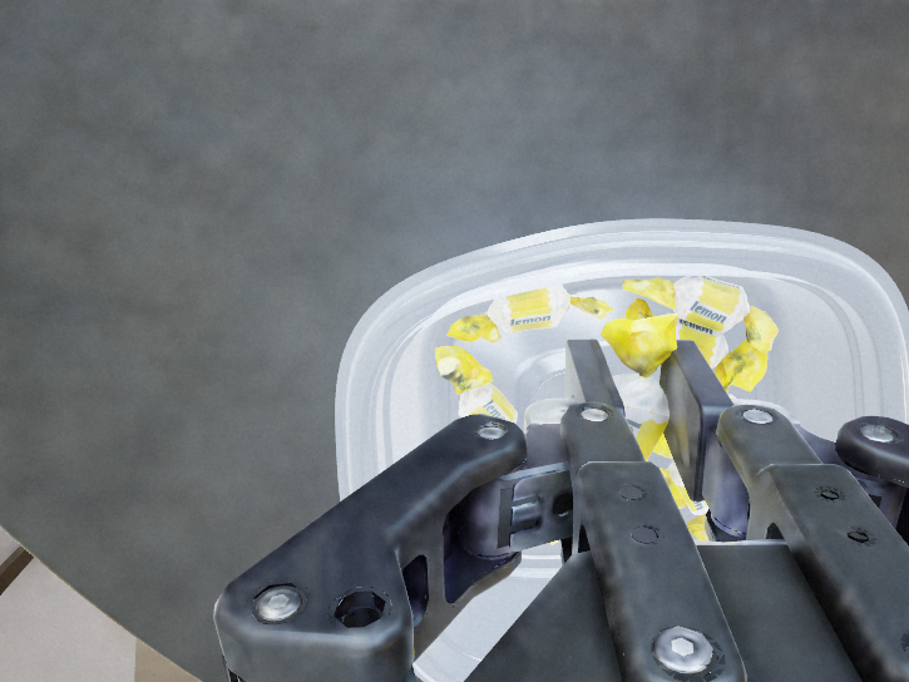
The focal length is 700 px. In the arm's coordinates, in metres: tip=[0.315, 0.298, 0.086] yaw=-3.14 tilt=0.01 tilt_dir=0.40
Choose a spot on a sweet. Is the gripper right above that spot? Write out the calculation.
Sweet: pixel (469, 384)
Where the gripper would land: (589, 279)
Gap right in the picture ≈ -0.041 m
Gap up in the picture ≈ -0.036 m
Picture right, in the arm's axes = (cos(yaw), sin(yaw)) = (cos(-3.14), sin(-3.14)) = (-1.000, -0.002)
Picture up, in the arm's axes = (-sin(yaw), cos(yaw)) = (0.002, -1.000)
Move = gap right × picture right + gap up × picture up = -0.041 × (-1.000, -0.002) + (-0.036) × (0.002, -1.000) = (0.041, 0.036) m
Goal = tip + move = (0.315, 0.298) + (0.041, 0.036) = (0.356, 0.334) m
Length of the move = √(0.041² + 0.036²) = 0.055 m
Lined up (within 0.02 m)? 0.055 ≥ 0.02, so no
